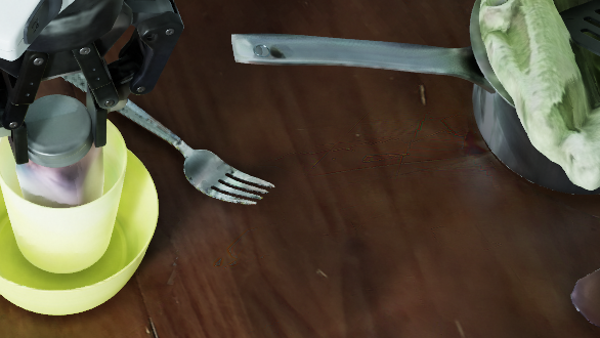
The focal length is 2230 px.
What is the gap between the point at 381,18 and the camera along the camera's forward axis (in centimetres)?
148.7

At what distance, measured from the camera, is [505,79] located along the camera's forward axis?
4.422 feet

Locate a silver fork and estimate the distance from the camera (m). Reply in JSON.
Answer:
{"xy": [202, 174], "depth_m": 1.398}

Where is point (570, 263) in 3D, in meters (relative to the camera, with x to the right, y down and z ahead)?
(0.168, 0.059, 1.381)

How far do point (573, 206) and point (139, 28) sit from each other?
35.2 cm

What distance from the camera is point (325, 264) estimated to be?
1.368 metres

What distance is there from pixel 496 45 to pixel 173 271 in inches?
9.47

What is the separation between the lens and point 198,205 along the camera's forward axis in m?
1.387

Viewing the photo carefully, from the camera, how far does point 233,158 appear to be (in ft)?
4.629

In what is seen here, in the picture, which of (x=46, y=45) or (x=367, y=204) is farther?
(x=367, y=204)

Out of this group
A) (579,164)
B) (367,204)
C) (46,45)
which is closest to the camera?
(46,45)

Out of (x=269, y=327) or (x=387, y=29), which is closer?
(x=269, y=327)

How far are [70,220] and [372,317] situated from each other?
0.646ft

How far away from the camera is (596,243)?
139.1 cm

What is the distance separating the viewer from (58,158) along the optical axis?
48.87 inches

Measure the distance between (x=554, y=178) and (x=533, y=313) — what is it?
0.092 metres

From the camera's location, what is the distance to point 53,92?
1.432 meters

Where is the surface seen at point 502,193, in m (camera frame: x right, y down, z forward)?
(0.128, 0.015, 1.409)
